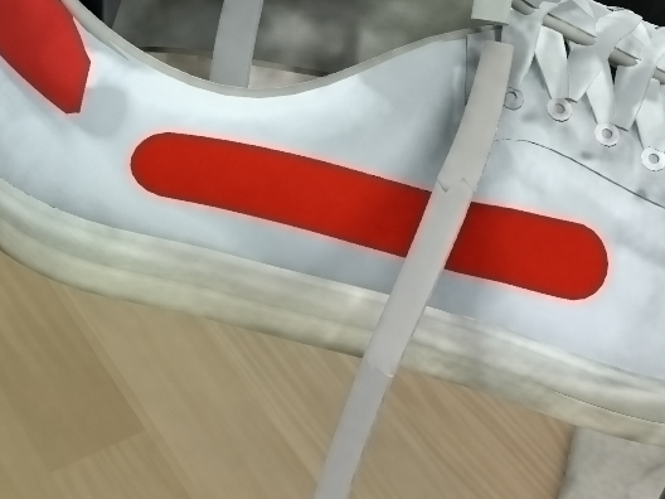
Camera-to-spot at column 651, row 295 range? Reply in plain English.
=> Estimated at 276mm.
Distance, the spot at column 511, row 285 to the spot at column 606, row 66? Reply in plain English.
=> The distance is about 49mm.
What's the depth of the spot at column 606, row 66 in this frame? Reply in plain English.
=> 282mm or so.
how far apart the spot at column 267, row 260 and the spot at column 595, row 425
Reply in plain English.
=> Roughly 75mm in a straight line.
